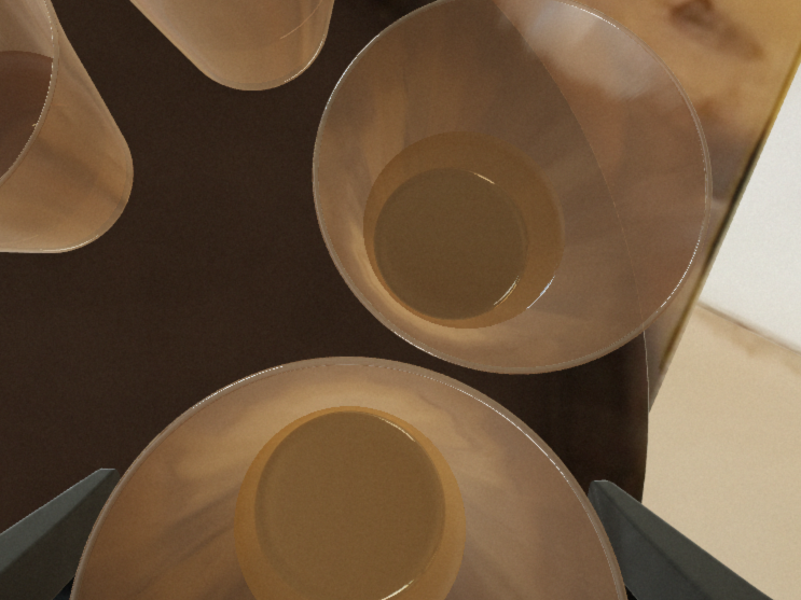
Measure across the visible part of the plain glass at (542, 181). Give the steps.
True size ≈ 7.8 cm
Edges: (312, 181), (711, 181)
Size in the image = 711 - 312 = 399 px
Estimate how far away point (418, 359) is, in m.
0.202
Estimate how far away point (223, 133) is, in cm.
21.5
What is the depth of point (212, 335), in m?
0.204
